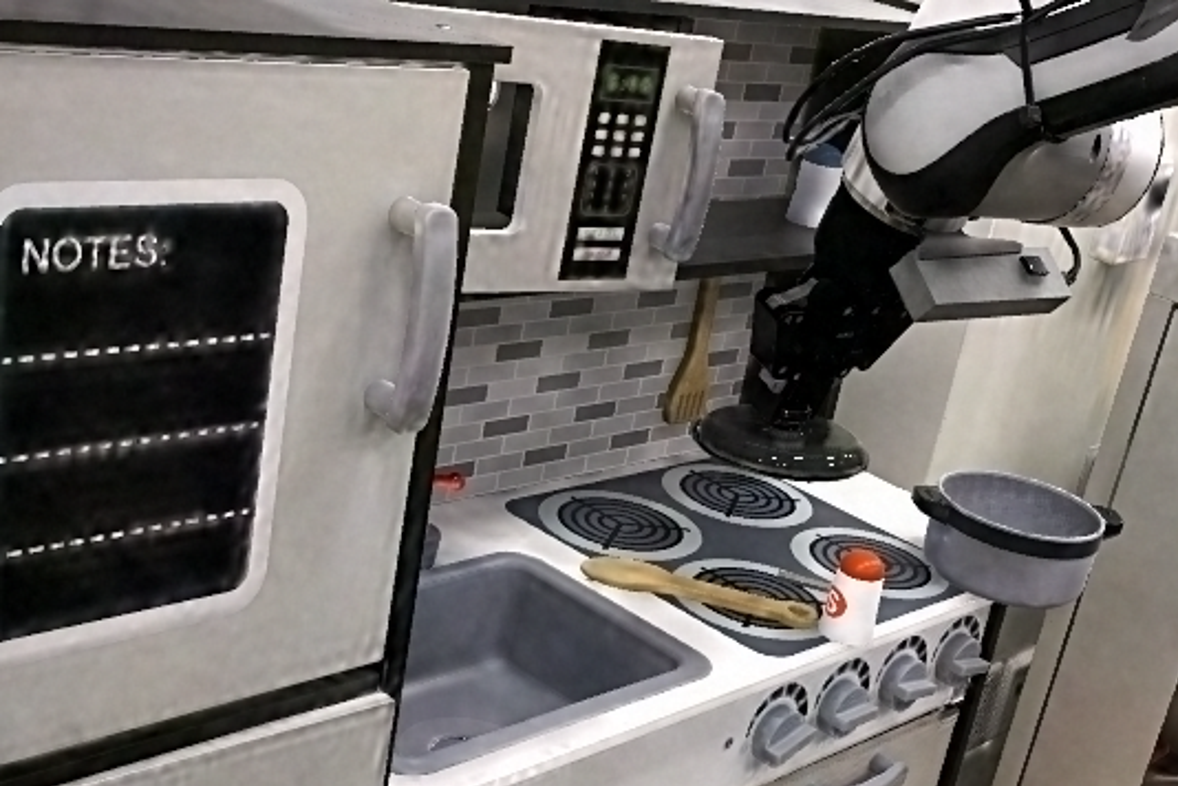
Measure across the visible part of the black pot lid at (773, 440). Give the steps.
True span ≈ 11.2 cm
Edges: (695, 440), (858, 440)
Span in pixels = 858 − 695 = 163 px
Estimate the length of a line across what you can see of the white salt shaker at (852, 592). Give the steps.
True span ≈ 6.2 cm
Edges: (843, 644), (861, 550)
Span in pixels = √((861 − 843)² + (644 − 550)²) = 96 px
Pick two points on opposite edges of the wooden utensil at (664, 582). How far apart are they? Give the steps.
True span ≈ 15.8 cm
Edges: (582, 564), (818, 617)
Span in pixels = √((818 − 582)² + (617 − 564)²) = 242 px
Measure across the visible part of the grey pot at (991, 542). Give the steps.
True span ≈ 13.0 cm
Edges: (918, 508), (1091, 566)
Span in pixels = √((1091 − 918)² + (566 − 508)²) = 182 px
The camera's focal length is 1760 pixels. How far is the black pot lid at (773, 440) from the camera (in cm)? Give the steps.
Depth = focal length × true span / span in pixels = 1760 × 11.2 / 163 = 120.9 cm
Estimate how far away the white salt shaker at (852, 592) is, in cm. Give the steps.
Depth = focal length × true span / span in pixels = 1760 × 6.2 / 96 = 113.7 cm
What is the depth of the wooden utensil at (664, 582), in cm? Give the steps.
Depth = focal length × true span / span in pixels = 1760 × 15.8 / 242 = 114.9 cm
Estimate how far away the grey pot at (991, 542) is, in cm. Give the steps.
Depth = focal length × true span / span in pixels = 1760 × 13.0 / 182 = 125.7 cm
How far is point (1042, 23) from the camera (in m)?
0.863
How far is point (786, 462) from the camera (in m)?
1.151
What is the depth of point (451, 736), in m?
1.060
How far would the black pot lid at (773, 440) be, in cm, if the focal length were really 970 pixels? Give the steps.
Depth = focal length × true span / span in pixels = 970 × 11.2 / 163 = 66.7 cm
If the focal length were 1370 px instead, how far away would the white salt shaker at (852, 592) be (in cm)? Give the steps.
Depth = focal length × true span / span in pixels = 1370 × 6.2 / 96 = 88.5 cm
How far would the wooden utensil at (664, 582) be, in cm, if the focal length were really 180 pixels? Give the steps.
Depth = focal length × true span / span in pixels = 180 × 15.8 / 242 = 11.8 cm
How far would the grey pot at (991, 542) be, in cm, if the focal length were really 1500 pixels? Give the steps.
Depth = focal length × true span / span in pixels = 1500 × 13.0 / 182 = 107.1 cm
